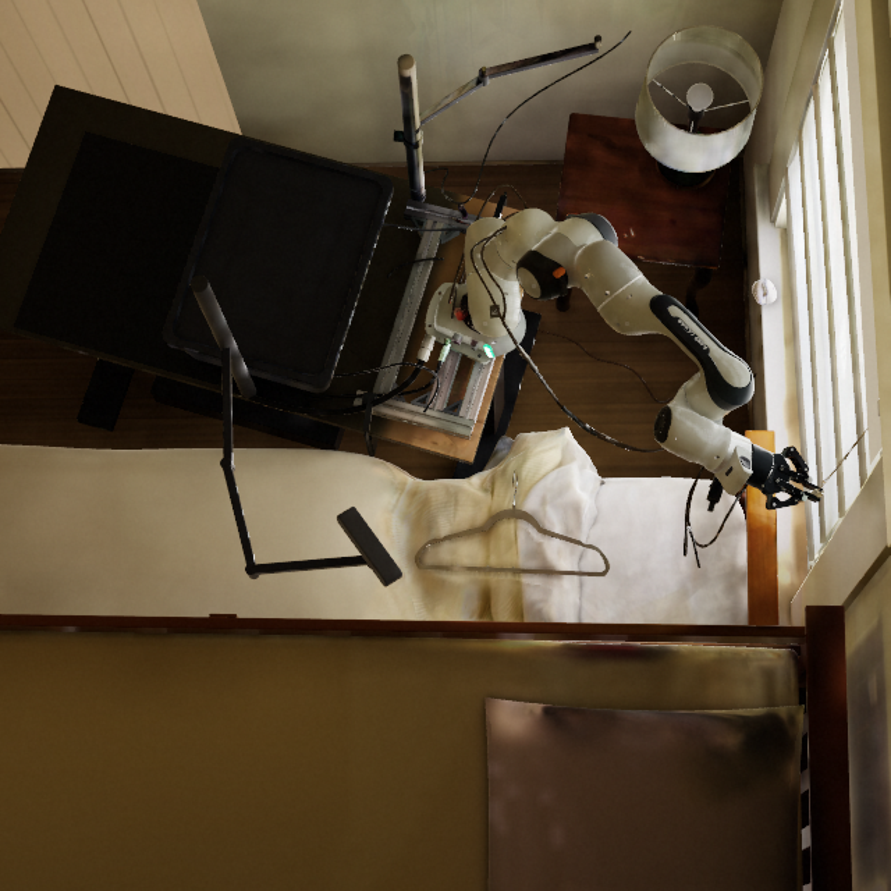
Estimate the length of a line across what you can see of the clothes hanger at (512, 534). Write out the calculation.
Physical size ≈ 16.6 cm
Edges: (511, 571), (515, 496)
Size in the image = √((515 − 511)² + (571 − 496)²) = 75 px
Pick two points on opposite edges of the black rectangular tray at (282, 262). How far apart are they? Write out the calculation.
Physical size ≈ 39.2 cm
Edges: (196, 234), (361, 289)
Size in the image = √((361 − 196)² + (289 − 234)²) = 174 px
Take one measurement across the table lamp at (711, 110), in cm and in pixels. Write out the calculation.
Physical size ≈ 26.7 cm
Edges: (640, 90), (753, 123)
Size in the image = √((753 − 640)² + (123 − 90)²) = 118 px
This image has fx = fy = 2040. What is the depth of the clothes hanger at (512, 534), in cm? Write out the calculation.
Distance = focal length × physical size / size in the image = 2040 × 16.6 / 75 = 451.5 cm
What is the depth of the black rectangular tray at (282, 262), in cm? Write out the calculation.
Distance = focal length × physical size / size in the image = 2040 × 39.2 / 174 = 459.6 cm
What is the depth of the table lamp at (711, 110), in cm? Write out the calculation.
Distance = focal length × physical size / size in the image = 2040 × 26.7 / 118 = 461.6 cm
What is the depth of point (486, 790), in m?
3.480
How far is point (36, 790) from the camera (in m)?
3.498
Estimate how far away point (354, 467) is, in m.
4.582
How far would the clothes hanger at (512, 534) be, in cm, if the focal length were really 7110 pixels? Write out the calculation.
Distance = focal length × physical size / size in the image = 7110 × 16.6 / 75 = 1573.7 cm
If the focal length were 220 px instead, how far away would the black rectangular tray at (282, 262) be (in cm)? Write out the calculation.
Distance = focal length × physical size / size in the image = 220 × 39.2 / 174 = 49.6 cm
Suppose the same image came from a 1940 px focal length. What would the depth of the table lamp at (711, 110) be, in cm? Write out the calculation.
Distance = focal length × physical size / size in the image = 1940 × 26.7 / 118 = 439.0 cm
